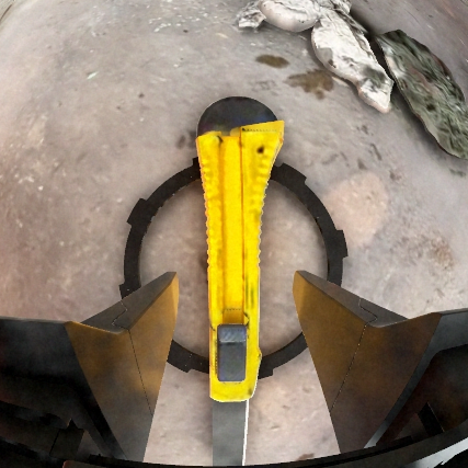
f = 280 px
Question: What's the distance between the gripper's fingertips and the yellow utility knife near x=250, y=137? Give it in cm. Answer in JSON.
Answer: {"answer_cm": 6.7}

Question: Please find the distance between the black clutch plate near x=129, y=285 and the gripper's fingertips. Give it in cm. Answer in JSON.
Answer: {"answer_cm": 5.8}

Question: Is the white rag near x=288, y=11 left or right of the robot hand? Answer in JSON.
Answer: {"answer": "right"}

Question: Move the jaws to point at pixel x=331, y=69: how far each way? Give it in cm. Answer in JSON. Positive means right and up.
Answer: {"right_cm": 6.2, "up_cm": 10.9}

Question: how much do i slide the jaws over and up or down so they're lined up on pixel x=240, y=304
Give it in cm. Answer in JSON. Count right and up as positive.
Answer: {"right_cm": 0.3, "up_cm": -1.5}

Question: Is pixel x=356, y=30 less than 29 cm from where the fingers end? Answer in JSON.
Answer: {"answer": true}

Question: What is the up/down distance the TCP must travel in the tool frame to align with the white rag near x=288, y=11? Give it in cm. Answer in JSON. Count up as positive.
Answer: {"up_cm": 14.8}

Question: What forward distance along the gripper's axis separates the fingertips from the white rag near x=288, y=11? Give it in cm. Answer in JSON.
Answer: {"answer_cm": 7.0}

